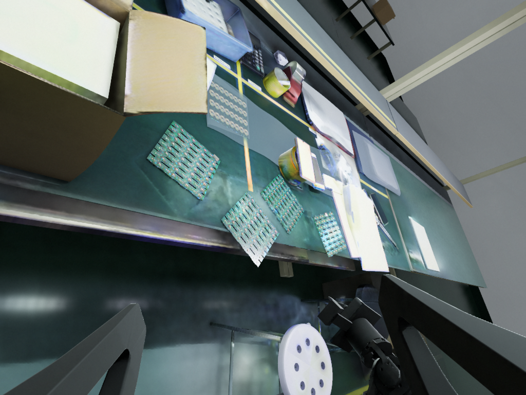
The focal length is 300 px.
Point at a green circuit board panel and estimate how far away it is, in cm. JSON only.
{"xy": [260, 225], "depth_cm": 73.4}
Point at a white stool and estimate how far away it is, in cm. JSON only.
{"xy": [313, 360], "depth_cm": 120.1}
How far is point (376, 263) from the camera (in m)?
1.127
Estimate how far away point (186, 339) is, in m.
1.305
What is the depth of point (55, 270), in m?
1.058
